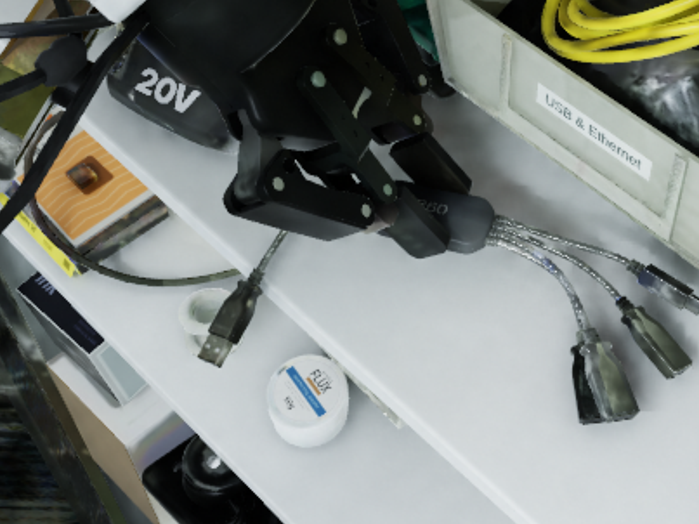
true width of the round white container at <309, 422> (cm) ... 6
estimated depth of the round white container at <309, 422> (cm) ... 85
